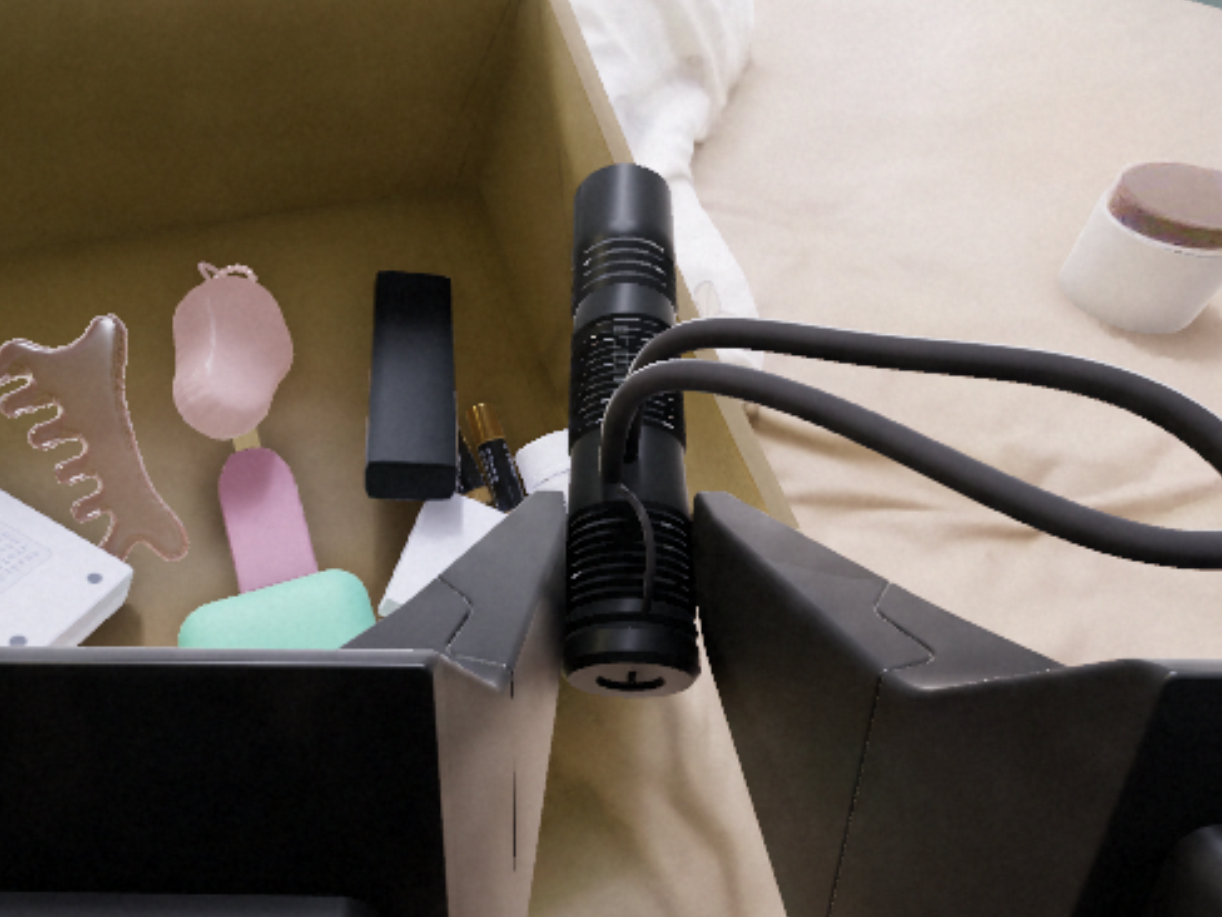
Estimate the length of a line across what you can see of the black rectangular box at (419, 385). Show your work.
Physical span ≈ 2.6 cm
Edges: (368, 385), (455, 385)
Apparent span = 455 − 368 = 87 px
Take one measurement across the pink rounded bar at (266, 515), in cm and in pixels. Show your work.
Physical span ≈ 2.3 cm
Edges: (225, 526), (302, 507)
Apparent span = √((302 − 225)² + (526 − 507)²) = 79 px
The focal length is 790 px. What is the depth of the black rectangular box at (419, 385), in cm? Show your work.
Depth = focal length × physical span ÷ apparent span = 790 × 2.6 ÷ 87 = 23.6 cm
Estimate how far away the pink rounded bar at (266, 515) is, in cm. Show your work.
Depth = focal length × physical span ÷ apparent span = 790 × 2.3 ÷ 79 = 23.0 cm
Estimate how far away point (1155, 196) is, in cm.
37.3
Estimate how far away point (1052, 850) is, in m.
0.042
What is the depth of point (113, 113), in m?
0.223
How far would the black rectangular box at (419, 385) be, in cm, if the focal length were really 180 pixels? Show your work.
Depth = focal length × physical span ÷ apparent span = 180 × 2.6 ÷ 87 = 5.4 cm
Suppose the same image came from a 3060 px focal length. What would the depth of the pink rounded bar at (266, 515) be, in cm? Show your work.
Depth = focal length × physical span ÷ apparent span = 3060 × 2.3 ÷ 79 = 89.1 cm
